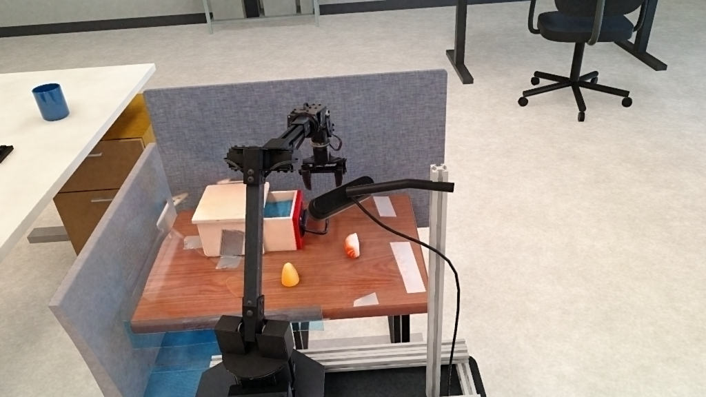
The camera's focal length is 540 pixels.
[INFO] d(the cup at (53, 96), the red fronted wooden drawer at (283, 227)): 1.0 metres.
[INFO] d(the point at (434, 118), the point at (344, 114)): 0.2 metres.
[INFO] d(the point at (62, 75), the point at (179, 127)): 1.1 metres.
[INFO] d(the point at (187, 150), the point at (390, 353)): 0.7 metres.
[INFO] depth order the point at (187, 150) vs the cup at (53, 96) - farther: The cup at (53, 96).
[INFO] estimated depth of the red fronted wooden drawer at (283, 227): 1.1 metres.
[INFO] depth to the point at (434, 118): 1.2 metres.
